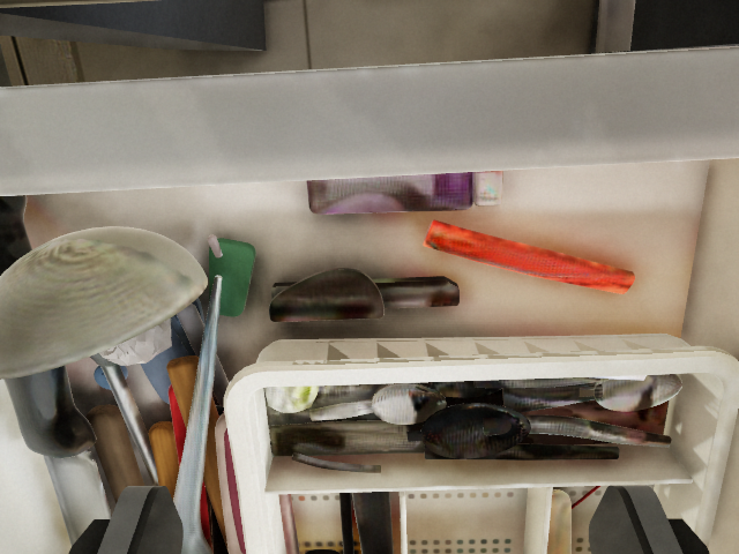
The range from the camera to the grey ladle is 177 mm.
The range from the camera to the red orange bar near 493,248 is 225 mm.
The range from the camera to the dark utensil near 343,301 is 226 mm.
The range from the camera to the grey blue utensil near 189,521 is 261 mm.
